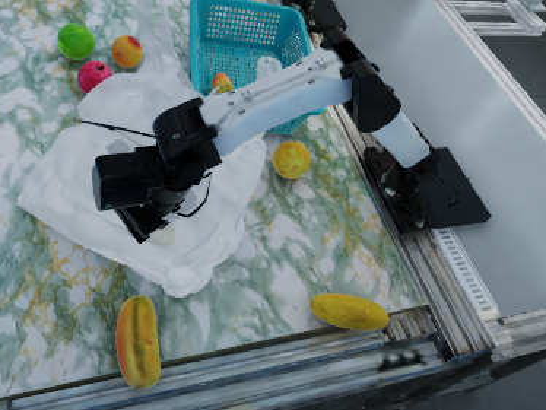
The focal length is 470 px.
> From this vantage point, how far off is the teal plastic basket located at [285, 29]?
About 1.102 m.
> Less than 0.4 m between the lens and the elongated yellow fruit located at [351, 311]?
No
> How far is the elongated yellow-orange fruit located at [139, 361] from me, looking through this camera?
Estimated at 0.625 m.
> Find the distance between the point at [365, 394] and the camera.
Approximately 1.524 m.
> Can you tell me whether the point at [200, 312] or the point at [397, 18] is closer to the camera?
Should be the point at [200, 312].
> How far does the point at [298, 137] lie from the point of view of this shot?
Approximately 0.995 m.
